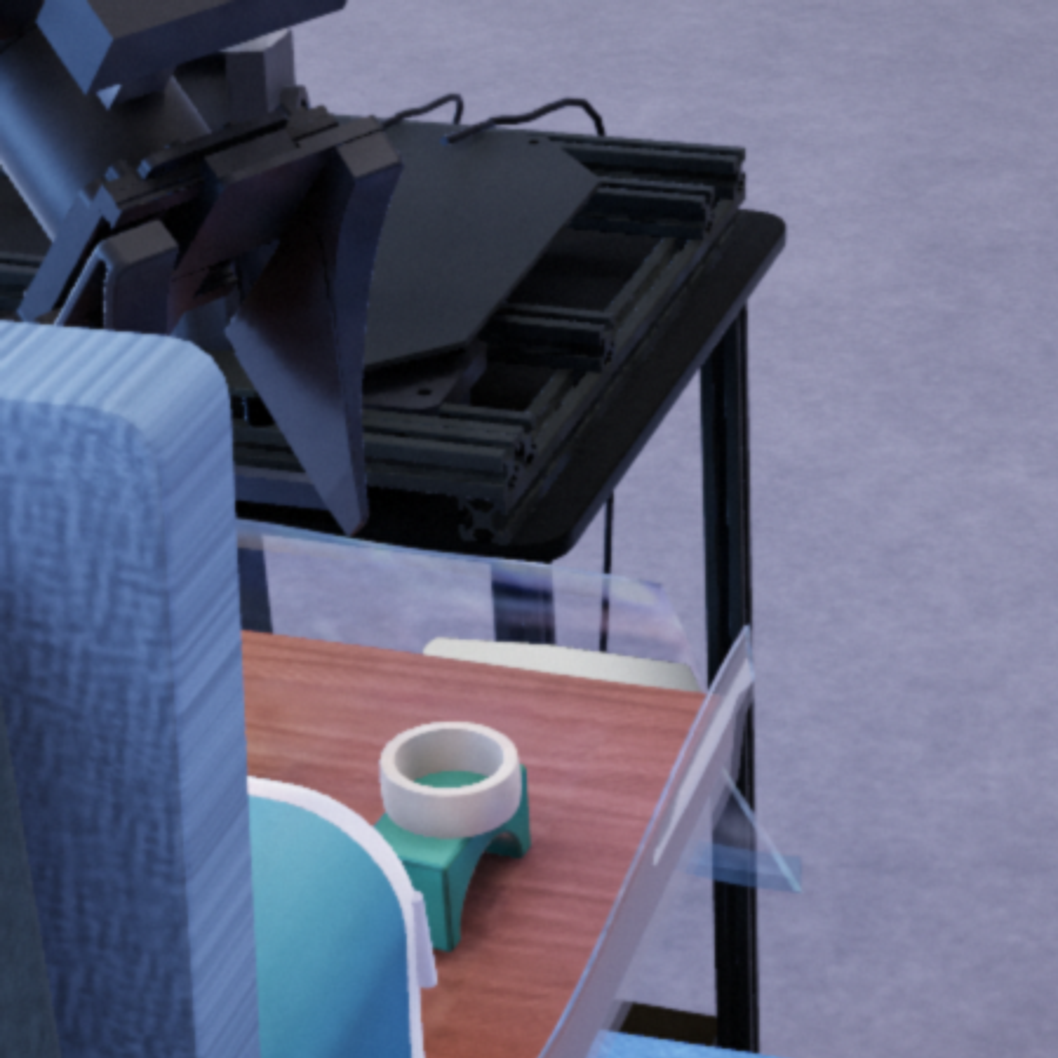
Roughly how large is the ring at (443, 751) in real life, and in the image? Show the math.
True span: about 4.1 cm
Opposite edges: (380, 780), (521, 780)
Apparent span = 521 - 380 = 141 px
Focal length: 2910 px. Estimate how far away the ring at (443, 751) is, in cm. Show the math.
Depth = focal length * true span / apparent span = 2910 * 4.1 / 141 = 84.6 cm
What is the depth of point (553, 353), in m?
1.23
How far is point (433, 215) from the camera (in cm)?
129.1
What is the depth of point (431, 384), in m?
1.18
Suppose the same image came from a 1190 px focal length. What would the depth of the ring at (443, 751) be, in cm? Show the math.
Depth = focal length * true span / apparent span = 1190 * 4.1 / 141 = 34.6 cm
